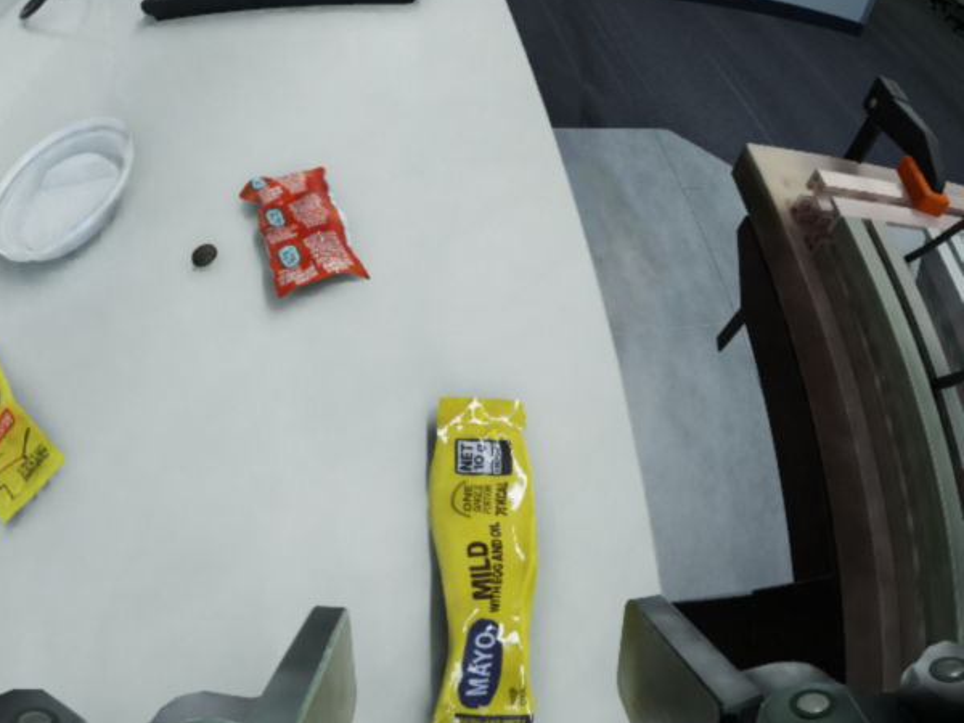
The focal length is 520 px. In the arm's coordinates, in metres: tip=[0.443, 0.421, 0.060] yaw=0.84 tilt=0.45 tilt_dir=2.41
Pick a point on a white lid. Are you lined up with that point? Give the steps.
White lid: pixel (39, 206)
Going straight down, the gripper lands at: (479, 632)
Gap right in the image ≈ -0.225 m
Gap up in the image ≈ 0.165 m
Image right, in the arm's axes = (cos(yaw), sin(yaw)) = (cos(0.84), sin(0.84)) = (0.667, 0.745)
Image up, in the arm's axes = (-sin(yaw), cos(yaw)) = (-0.745, 0.667)
Move = gap right × image right + gap up × image up = -0.225 × (0.667, 0.745) + 0.165 × (-0.745, 0.667) = (-0.273, -0.058) m
New position = tip + move = (0.443, 0.421) + (-0.273, -0.058) = (0.170, 0.363) m
Distance to move = √((-0.273)² + (-0.058)²) = 0.279 m
Lined up (within 0.02 m)? 0.279 ≥ 0.02, so no
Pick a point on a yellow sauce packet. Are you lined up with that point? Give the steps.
Yellow sauce packet: pixel (474, 455)
Going straight down, the gripper lands at: (479, 632)
Gap right in the image ≈ 0.000 m
Gap up in the image ≈ 0.051 m
Image right, in the arm's axes = (cos(yaw), sin(yaw)) = (cos(0.84), sin(0.84)) = (0.667, 0.745)
Image up, in the arm's axes = (-sin(yaw), cos(yaw)) = (-0.745, 0.667)
Move = gap right × image right + gap up × image up = 0.000 × (0.667, 0.745) + 0.051 × (-0.745, 0.667) = (-0.038, 0.034) m
New position = tip + move = (0.443, 0.421) + (-0.038, 0.034) = (0.405, 0.455) m
Distance to move = √((-0.038)² + 0.034²) = 0.051 m
Lined up (within 0.02 m)? 0.051 ≥ 0.02, so no
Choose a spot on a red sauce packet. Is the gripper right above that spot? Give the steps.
Red sauce packet: pixel (312, 212)
Going straight down, the gripper lands at: (479, 632)
Gap right in the image ≈ -0.060 m
Gap up in the image ≈ 0.144 m
Image right, in the arm's axes = (cos(yaw), sin(yaw)) = (cos(0.84), sin(0.84)) = (0.667, 0.745)
Image up, in the arm's axes = (-sin(yaw), cos(yaw)) = (-0.745, 0.667)
Move = gap right × image right + gap up × image up = -0.060 × (0.667, 0.745) + 0.144 × (-0.745, 0.667) = (-0.147, 0.051) m
New position = tip + move = (0.443, 0.421) + (-0.147, 0.051) = (0.296, 0.472) m
Distance to move = √((-0.147)² + 0.051²) = 0.156 m
Lined up (within 0.02 m)? 0.156 ≥ 0.02, so no
